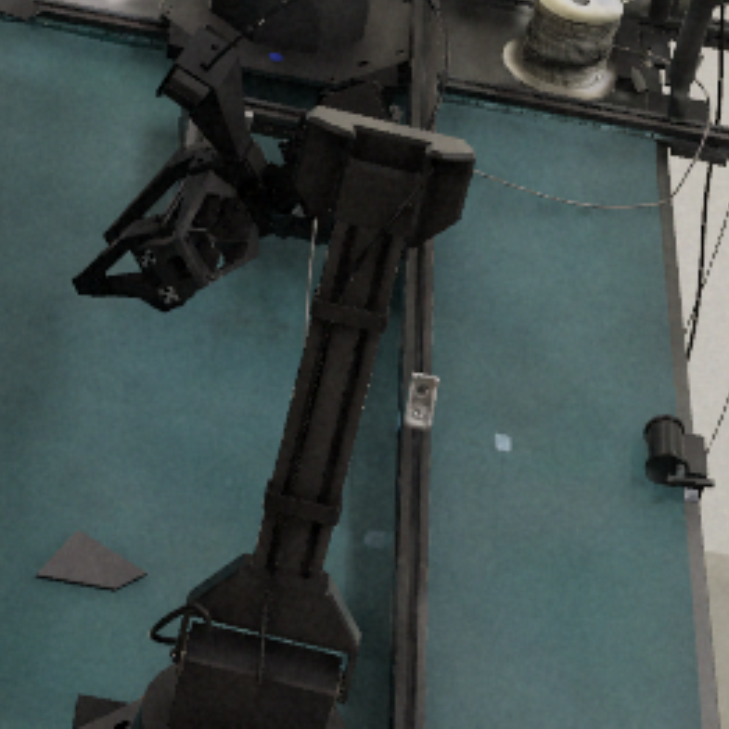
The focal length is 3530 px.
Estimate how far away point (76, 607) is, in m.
2.275
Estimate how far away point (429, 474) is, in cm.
239.0
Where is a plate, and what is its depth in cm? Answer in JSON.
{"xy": [104, 563], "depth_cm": 231.0}
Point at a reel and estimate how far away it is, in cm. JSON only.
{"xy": [549, 40], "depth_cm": 287.8}
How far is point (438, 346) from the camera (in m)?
2.576
